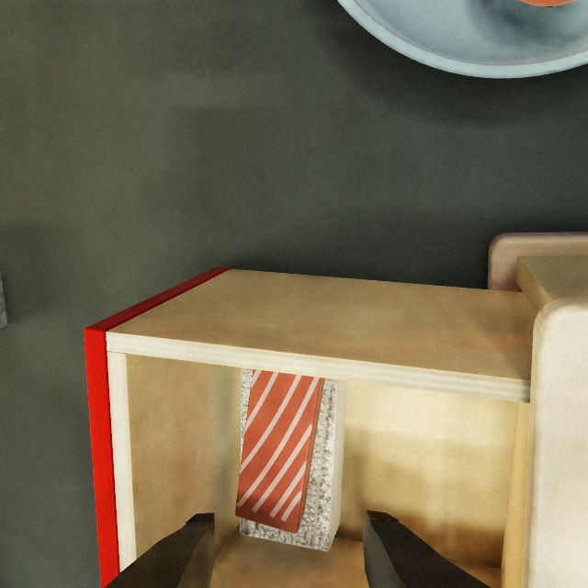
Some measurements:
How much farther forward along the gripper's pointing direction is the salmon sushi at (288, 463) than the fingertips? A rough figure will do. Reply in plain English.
Depth-wise, along the approach, the salmon sushi at (288, 463) lies in front of the fingers by 6 centimetres.

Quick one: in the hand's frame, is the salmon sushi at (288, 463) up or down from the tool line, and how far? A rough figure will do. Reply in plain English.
For the arm to point straight at the salmon sushi at (288, 463), its up/down shift in the gripper's frame is 2 centimetres down.

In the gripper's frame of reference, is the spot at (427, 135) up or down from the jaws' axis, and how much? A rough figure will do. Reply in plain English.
In the wrist view, the vertical jog that puts the tool tip in line with the spot at (427, 135) is 9 centimetres up.

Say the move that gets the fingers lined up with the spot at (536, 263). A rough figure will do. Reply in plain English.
Getting the TCP in line with the spot at (536, 263) takes 8 centimetres to the right and 5 centimetres up.

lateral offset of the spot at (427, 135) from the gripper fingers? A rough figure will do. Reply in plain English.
Seen from the wrist camera, the spot at (427, 135) is offset from the fingertips by 5 centimetres to the right.

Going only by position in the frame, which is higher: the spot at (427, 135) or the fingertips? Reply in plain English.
The spot at (427, 135) is higher in the frame.

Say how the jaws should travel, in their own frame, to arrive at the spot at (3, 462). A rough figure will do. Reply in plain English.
Measured from the fingertips in the gripper frame, the spot at (3, 462) lies 13 centimetres to the left, 6 centimetres down and 13 centimetres forward.

